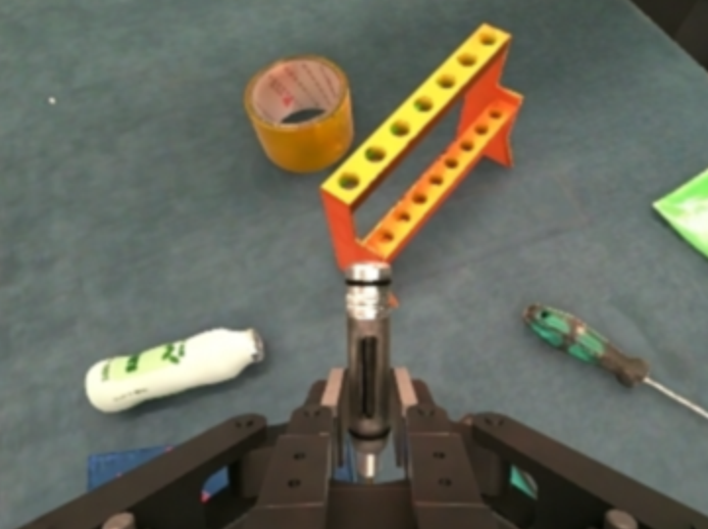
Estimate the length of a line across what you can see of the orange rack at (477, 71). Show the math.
Actual span ≈ 18.6 cm
Edges: (336, 256), (504, 88)
Span in pixels = sqrt((504 - 336)^2 + (256 - 88)^2) = 238 px
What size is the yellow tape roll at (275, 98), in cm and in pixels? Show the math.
Actual span ≈ 10.0 cm
Edges: (292, 56), (305, 172)
Span in pixels = sqrt((305 - 292)^2 + (172 - 56)^2) = 117 px
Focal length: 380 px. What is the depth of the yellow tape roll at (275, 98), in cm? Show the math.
Depth = focal length * actual span / span in pixels = 380 * 10.0 / 117 = 32.5 cm
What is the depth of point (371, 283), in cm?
13.8
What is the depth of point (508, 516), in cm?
9.7
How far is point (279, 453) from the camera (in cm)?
8.2
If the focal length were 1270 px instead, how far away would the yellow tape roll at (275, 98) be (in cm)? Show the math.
Depth = focal length * actual span / span in pixels = 1270 * 10.0 / 117 = 108.5 cm
